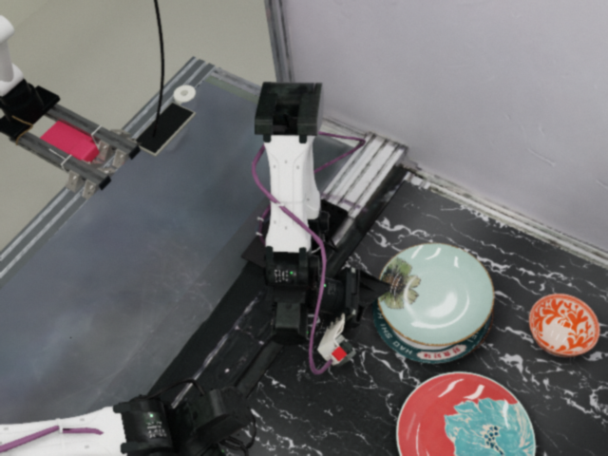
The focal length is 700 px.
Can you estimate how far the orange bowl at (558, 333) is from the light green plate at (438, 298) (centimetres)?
21 centimeters
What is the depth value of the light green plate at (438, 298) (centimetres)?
122 centimeters
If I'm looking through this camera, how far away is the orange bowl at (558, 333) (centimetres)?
121 centimeters
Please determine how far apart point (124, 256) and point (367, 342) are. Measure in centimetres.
51 centimeters
